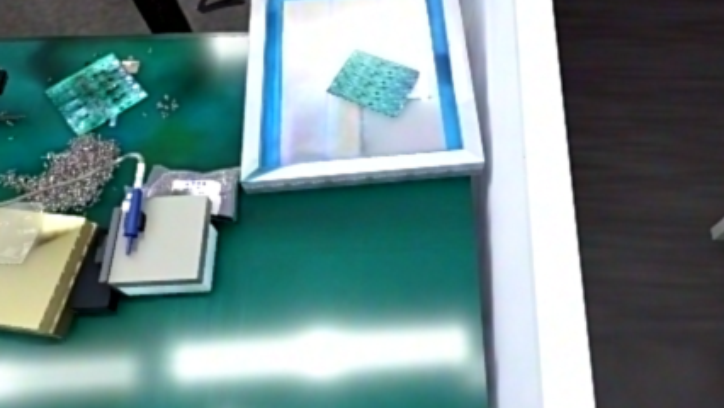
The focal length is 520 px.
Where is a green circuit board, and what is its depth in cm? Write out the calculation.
Pixel: (80, 89)
Edge pixels: (63, 113), (129, 73)
Size in pixels = √((129 - 63)² + (113 - 73)²) = 77 px
Real size ≈ 14.7 cm
Distance = focal length · real size / size in pixels = 520 · 14.7 / 77 = 99.3 cm
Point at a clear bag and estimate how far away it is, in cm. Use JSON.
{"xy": [0, 230], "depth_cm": 83.3}
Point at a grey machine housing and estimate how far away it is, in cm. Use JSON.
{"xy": [170, 237], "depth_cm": 83.0}
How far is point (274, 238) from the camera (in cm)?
89.4
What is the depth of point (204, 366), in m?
0.808
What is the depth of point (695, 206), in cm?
174.5
